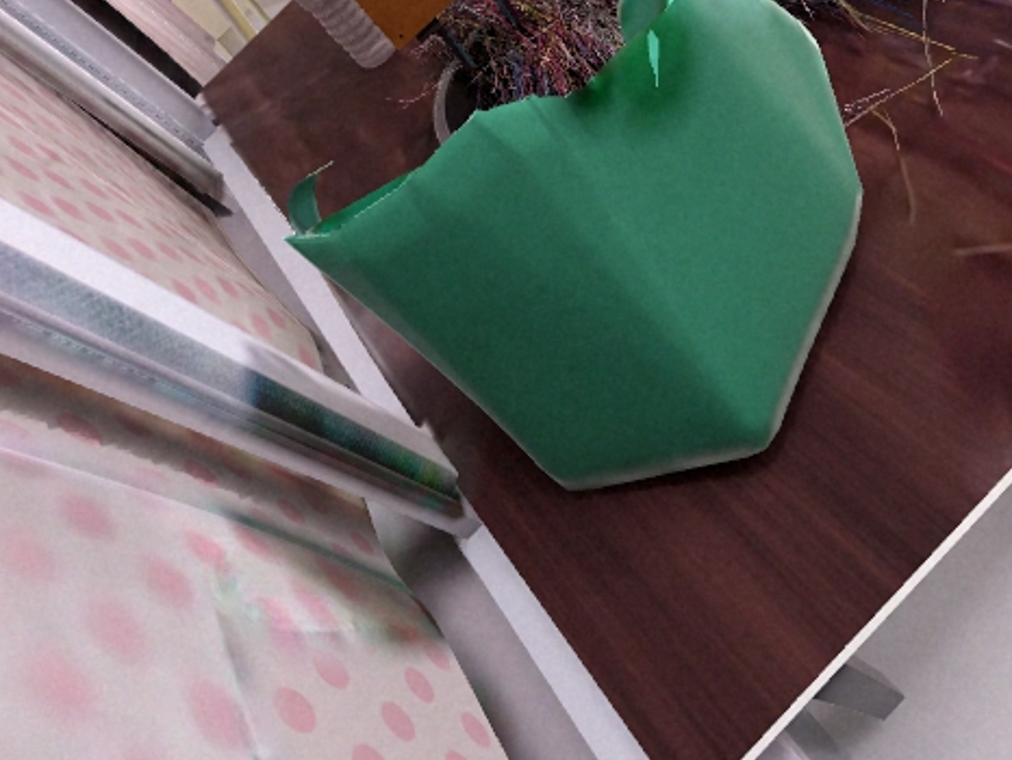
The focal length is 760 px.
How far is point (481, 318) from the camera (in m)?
0.42
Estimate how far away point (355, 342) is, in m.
0.81
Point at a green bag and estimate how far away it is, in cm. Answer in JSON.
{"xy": [689, 159], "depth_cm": 38.7}
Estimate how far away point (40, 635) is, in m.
0.28
